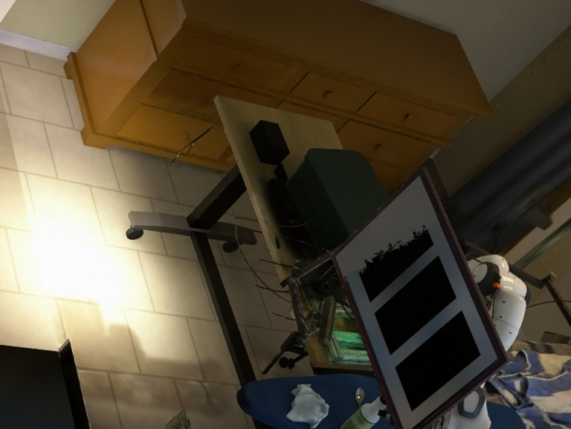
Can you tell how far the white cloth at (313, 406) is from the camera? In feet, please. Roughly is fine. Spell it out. Fourteen feet
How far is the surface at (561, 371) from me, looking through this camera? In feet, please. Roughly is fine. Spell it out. Nineteen feet
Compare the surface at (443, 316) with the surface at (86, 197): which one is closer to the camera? The surface at (443, 316)
